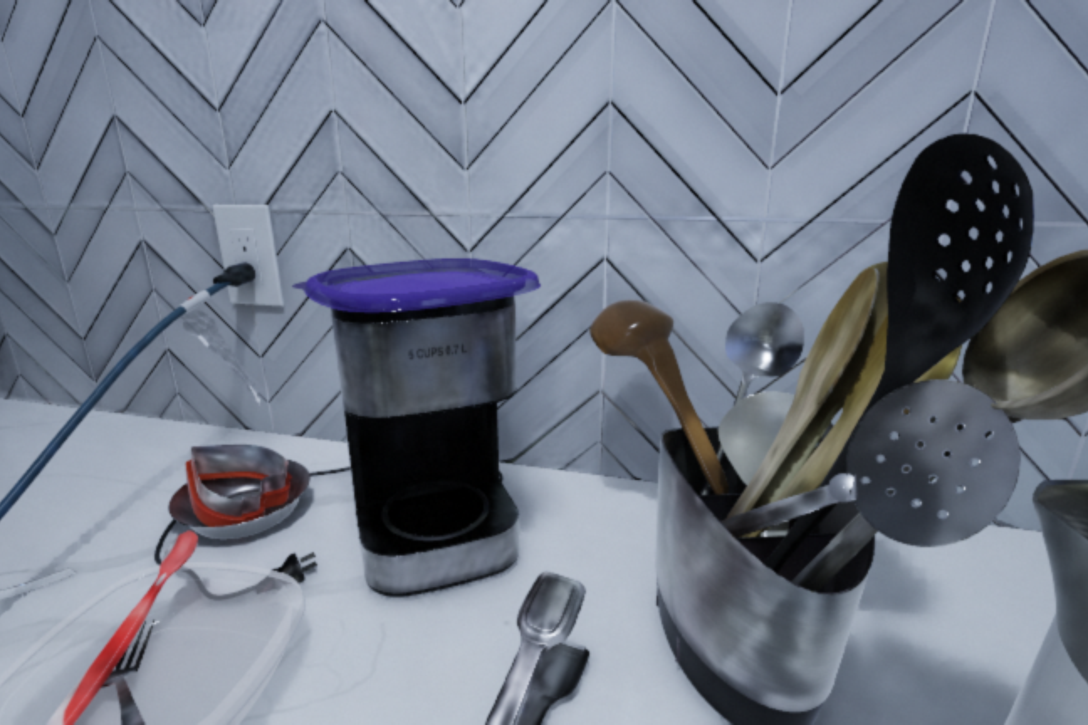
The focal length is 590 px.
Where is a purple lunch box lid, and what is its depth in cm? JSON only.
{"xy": [486, 272], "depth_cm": 54.0}
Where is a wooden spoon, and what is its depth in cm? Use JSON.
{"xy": [628, 319], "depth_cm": 53.0}
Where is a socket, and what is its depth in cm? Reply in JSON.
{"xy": [247, 225], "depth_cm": 70.7}
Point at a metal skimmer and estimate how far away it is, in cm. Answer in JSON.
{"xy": [949, 412], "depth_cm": 27.6}
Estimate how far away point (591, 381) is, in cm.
66.1
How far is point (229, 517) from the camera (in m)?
0.582
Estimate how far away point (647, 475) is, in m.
0.681
